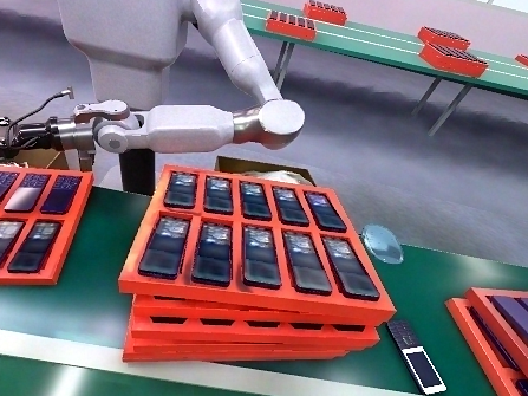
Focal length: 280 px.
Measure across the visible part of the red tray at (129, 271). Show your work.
True size ≈ 37.8 cm
Opposite edges: (139, 227), (366, 253)
Size in pixels = √((366 − 139)² + (253 − 227)²) = 228 px
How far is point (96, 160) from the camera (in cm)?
180.7
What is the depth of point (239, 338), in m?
0.418
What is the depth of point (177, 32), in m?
0.676
